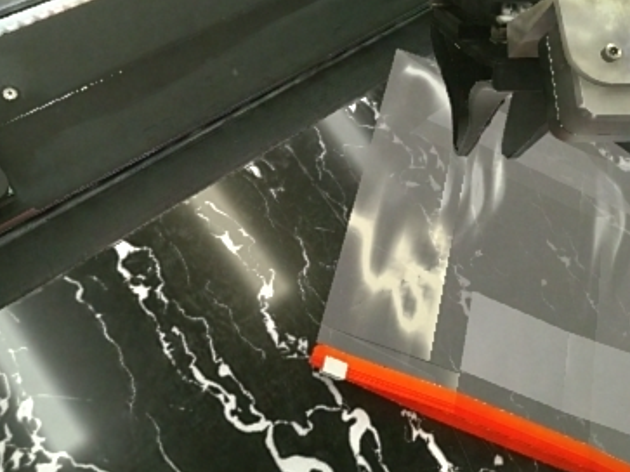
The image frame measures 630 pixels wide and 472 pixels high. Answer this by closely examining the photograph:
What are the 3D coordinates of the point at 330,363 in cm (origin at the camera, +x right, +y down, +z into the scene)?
(0.9, 7.7, 40.2)

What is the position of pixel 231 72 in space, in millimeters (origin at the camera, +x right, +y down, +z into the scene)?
(-61, -120, 454)

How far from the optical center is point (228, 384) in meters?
0.40

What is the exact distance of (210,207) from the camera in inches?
16.63

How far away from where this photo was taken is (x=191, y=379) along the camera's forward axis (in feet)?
1.27

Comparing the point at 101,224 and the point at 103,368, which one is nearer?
the point at 103,368

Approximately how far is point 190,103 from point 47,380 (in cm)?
20.0

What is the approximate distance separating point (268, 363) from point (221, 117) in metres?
0.17

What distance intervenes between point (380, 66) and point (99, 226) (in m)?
0.27

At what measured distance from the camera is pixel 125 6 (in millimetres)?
433

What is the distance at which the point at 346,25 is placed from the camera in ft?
1.66

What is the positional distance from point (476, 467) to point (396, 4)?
0.36 m

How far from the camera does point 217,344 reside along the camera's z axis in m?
0.40

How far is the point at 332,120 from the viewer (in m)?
0.48

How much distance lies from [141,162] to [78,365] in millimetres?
136

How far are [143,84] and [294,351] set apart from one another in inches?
8.10

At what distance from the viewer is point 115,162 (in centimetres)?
40.3

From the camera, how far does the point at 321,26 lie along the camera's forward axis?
1.626ft

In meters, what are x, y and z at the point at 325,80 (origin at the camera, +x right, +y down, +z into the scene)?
(0.008, -0.124, 0.499)
